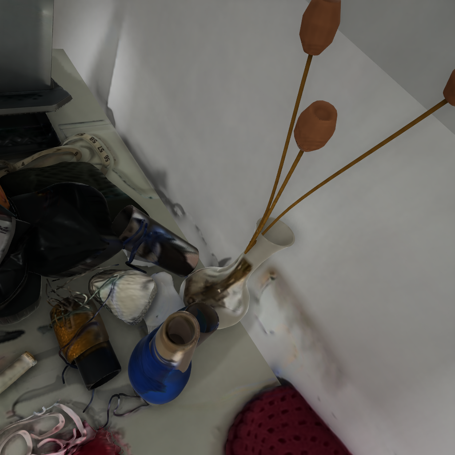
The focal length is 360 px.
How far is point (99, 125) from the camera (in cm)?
70.9
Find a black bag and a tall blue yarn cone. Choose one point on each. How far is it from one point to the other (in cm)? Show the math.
Black bag: pixel (20, 301), depth ≈ 40.4 cm
Tall blue yarn cone: pixel (165, 345), depth ≈ 33.8 cm
Difference in the image plane ≈ 17.8 cm
Depth difference = 40.4 − 33.8 = 6.6 cm
Distance = √(difference in the image plane² + depth difference²) = √(17.8² + 6.6²) = 19.0 cm
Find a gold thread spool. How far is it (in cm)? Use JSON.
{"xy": [91, 367], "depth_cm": 41.2}
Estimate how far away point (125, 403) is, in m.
0.441
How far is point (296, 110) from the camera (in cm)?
28.8
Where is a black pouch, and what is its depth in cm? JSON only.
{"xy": [84, 229], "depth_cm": 44.0}
